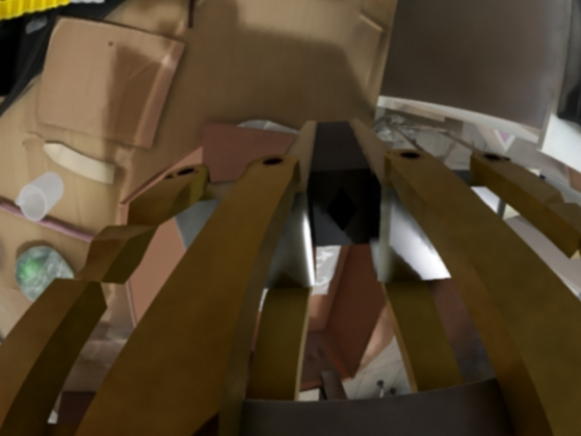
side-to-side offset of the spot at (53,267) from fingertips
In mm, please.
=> 297 left
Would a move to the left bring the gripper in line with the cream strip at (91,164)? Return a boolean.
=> True
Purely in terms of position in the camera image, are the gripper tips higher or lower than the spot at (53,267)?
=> Higher
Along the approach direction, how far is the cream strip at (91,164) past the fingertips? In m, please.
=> 0.089
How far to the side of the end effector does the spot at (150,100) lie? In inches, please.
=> 6.3 left
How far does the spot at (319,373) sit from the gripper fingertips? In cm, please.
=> 31.8
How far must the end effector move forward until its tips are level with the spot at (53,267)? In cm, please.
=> 4.0
